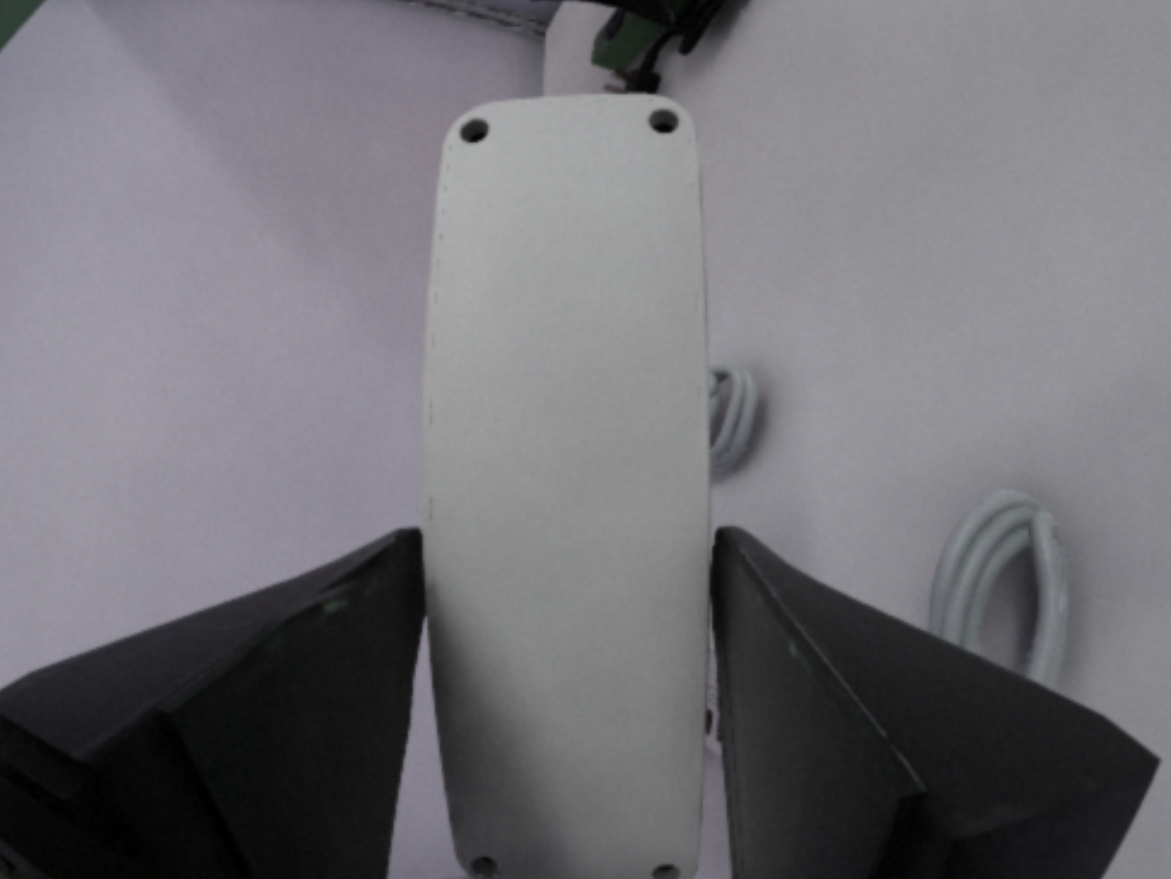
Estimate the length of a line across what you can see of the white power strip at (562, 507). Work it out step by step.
True size ≈ 4.8 cm
Opposite edges: (422, 507), (709, 507)
Apparent size = 709 - 422 = 287 px
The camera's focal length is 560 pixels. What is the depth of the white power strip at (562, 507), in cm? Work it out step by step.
Depth = focal length * true size / apparent size = 560 * 4.8 / 287 = 9.4 cm
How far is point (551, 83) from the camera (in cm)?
66.2
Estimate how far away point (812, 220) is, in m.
0.246
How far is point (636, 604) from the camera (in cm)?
9.0
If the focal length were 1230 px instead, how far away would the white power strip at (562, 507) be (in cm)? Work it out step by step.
Depth = focal length * true size / apparent size = 1230 * 4.8 / 287 = 20.6 cm
